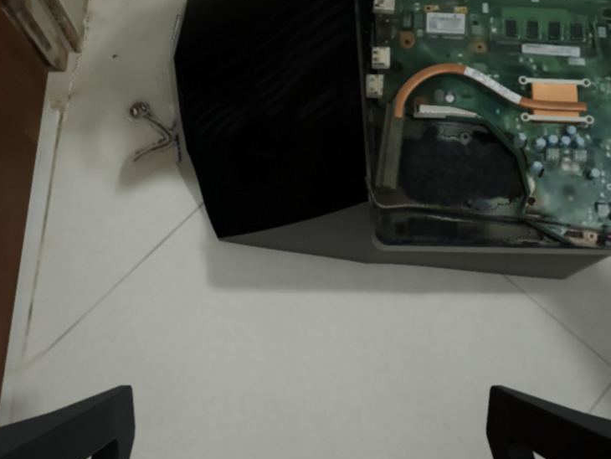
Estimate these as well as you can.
Input: Operator check: the surface at (403, 7) left or right of TCP?
A) right
B) left
Output: A
Input: The copper heat sink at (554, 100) within 70 cm of the fingers' ends?
A) No
B) Yes
Output: B
Input: Work out where to send the fingers, relative to themselves, to reach the surface at (446, 178).
A) left 9.6 cm / up 0.8 cm / forward 25.0 cm
B) right 9.6 cm / up 0.8 cm / forward 25.0 cm
Output: B
